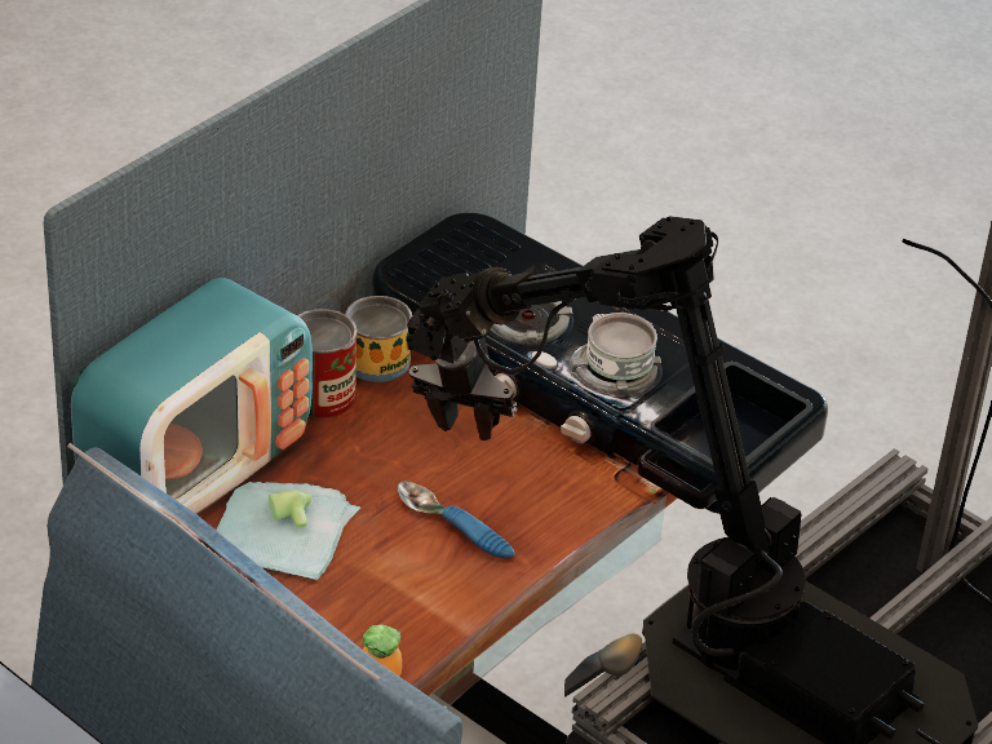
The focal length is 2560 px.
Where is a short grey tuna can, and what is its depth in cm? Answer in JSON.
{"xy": [628, 339], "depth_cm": 247.7}
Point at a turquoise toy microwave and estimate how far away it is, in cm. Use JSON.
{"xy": [156, 397], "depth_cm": 225.3}
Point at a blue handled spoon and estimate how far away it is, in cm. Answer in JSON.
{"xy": [478, 536], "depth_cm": 233.7}
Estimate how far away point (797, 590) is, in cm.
213.8
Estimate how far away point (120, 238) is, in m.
2.270
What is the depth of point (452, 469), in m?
2.426
